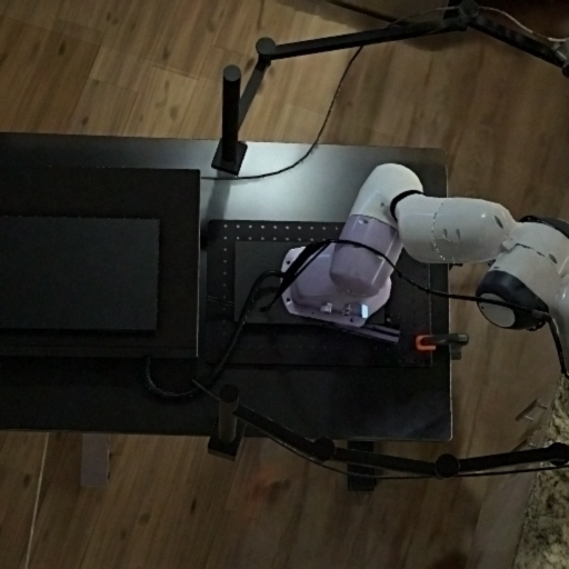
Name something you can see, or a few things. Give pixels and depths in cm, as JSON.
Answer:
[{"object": "flat black panel", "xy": [76, 283], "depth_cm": 255.6}]

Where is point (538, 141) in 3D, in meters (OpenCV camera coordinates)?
(0.735, -0.414, 3.792)

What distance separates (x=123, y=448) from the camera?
346.9cm

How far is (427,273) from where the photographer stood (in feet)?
8.858

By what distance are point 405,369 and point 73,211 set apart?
738 millimetres

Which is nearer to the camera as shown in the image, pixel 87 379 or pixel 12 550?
pixel 87 379

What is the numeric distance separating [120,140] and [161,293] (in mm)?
384

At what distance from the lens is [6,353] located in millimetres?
2597

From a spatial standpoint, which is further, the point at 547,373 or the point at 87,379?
the point at 547,373

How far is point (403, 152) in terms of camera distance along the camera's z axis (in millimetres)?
2788

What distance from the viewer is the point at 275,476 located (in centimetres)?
346.9

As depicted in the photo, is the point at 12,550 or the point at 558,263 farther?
the point at 12,550

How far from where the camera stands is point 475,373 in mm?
3579

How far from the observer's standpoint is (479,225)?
209.4 centimetres

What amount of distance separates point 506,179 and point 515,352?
1.678 ft

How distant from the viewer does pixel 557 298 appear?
2.074m

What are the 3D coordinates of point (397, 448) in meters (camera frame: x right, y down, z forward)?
(0.302, 0.439, 3.508)

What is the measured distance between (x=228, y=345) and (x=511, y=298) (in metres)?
0.743
